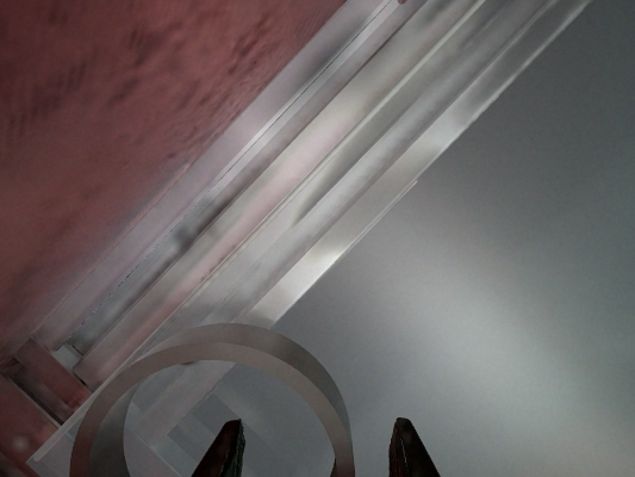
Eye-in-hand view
Question: Please report the distance between the lens and the surface at column 41, row 330. Measure in inches.
Answer: About 5.2 inches

Question: If I'm looking through this camera, how far away is the surface at column 32, row 32 in inches?
Answer: About 2.0 inches

Question: How far would I have to move to get from the surface at column 32, row 32 to the surface at column 236, row 56 in a straight line in inches?
Answer: About 2.1 inches

Question: Guess how far the surface at column 106, row 144 is from the lens. Measure in inches.
Answer: About 3.3 inches

Question: If I'm looking through this camera, how far away is the surface at column 267, row 17 in inches?
Answer: About 3.7 inches

